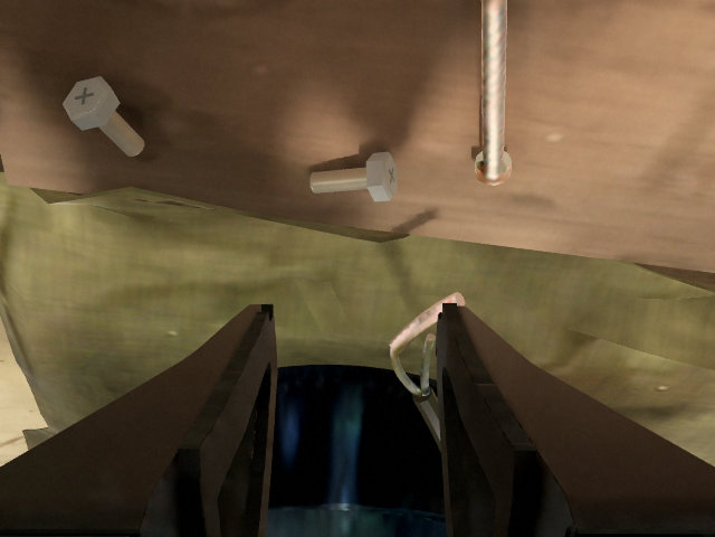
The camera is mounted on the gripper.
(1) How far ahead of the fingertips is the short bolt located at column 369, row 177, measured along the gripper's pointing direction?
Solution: 3.4 cm
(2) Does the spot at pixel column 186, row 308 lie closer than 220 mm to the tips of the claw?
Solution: yes
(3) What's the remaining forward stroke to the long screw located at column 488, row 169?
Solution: 3.5 cm
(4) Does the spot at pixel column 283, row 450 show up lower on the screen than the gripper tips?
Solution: yes
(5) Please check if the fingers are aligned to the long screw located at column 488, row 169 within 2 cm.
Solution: no
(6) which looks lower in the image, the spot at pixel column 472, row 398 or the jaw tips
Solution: the spot at pixel column 472, row 398
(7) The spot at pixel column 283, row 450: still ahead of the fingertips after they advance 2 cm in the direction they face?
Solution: yes
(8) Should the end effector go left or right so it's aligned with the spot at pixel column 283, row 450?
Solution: left
